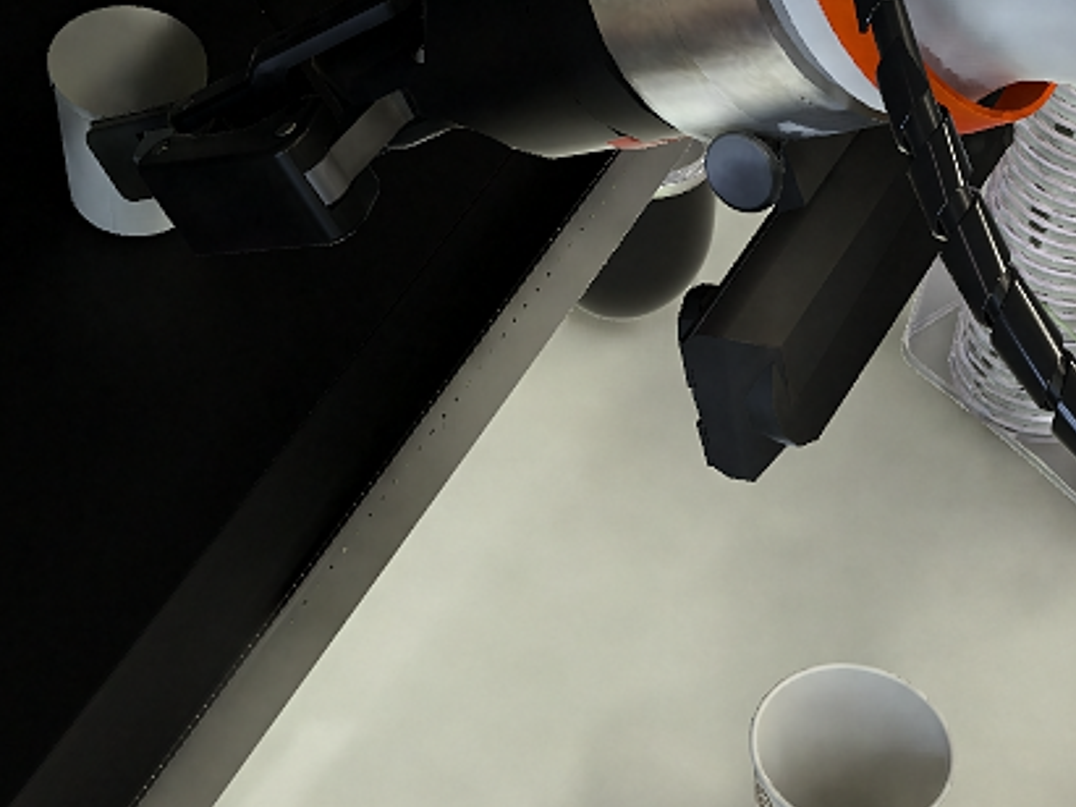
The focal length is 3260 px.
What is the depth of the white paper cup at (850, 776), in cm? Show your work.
True span ≈ 8.6 cm
Edge pixels: (753, 776), (954, 776)
Apparent span = 954 - 753 = 201 px
Depth = focal length * true span / apparent span = 3260 * 8.6 / 201 = 139.5 cm
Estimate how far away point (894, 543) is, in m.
1.608
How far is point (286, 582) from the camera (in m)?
0.766
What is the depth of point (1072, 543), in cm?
161.3
